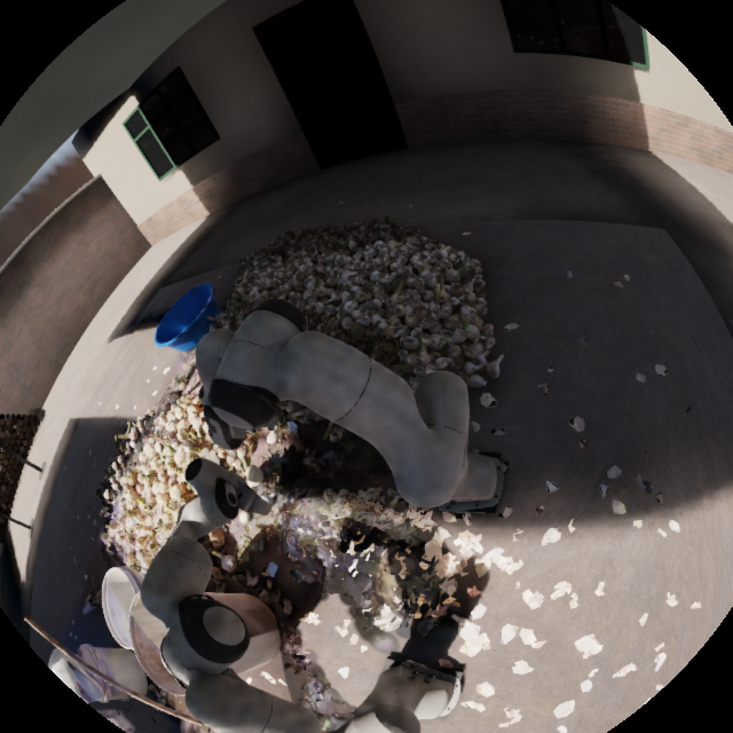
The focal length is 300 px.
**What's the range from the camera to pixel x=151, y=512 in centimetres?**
96.9cm.

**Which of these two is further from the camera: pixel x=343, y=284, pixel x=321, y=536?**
Pixel x=343, y=284.

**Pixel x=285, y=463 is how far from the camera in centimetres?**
97.8cm.

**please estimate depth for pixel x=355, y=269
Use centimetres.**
135.7cm.

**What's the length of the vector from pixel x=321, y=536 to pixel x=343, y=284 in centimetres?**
95.2cm.

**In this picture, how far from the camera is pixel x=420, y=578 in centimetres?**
63.4cm.

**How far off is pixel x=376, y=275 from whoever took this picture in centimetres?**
119.0cm.

